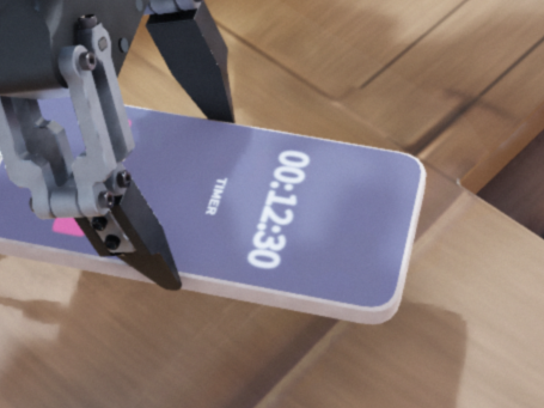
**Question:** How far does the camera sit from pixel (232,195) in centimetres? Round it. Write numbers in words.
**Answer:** Forty-nine centimetres

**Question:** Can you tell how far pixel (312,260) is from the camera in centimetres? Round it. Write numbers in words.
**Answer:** Forty-seven centimetres

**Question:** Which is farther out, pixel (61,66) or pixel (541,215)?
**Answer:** Pixel (541,215)

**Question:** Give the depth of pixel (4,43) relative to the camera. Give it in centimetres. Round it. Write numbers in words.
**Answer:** Forty centimetres

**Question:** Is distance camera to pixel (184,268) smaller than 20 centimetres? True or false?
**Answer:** False

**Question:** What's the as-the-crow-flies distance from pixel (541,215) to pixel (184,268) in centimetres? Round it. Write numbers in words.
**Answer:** Twenty-two centimetres

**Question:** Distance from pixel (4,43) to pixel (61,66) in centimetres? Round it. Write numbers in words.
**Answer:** Two centimetres

